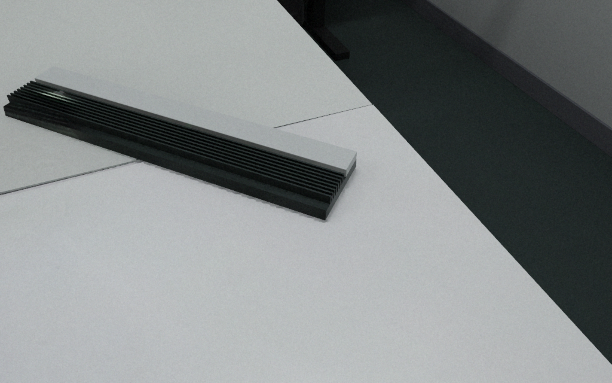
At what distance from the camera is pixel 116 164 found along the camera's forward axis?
0.567 m

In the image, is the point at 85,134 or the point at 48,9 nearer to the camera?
the point at 85,134

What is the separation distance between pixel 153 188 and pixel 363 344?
0.905ft

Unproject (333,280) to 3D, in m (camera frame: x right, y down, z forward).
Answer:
(0.025, 0.080, 0.458)

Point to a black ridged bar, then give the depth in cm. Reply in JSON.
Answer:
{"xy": [238, 149], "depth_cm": 55.3}

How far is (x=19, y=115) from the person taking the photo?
61.7 cm

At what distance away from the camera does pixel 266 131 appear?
0.576 m

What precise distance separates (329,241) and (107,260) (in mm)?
207

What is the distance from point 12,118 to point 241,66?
0.987ft

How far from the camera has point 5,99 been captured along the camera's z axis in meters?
0.655

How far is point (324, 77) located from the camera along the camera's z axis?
71.6 centimetres

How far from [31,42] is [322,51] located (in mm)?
438

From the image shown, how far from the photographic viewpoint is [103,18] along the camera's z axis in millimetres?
833

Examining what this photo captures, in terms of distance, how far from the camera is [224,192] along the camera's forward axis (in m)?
0.538

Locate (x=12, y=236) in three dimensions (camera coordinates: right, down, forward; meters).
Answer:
(-0.280, 0.043, 0.488)

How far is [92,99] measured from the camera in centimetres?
61.8

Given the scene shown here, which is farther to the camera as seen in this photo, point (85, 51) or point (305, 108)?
point (85, 51)

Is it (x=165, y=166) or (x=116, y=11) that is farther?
(x=116, y=11)
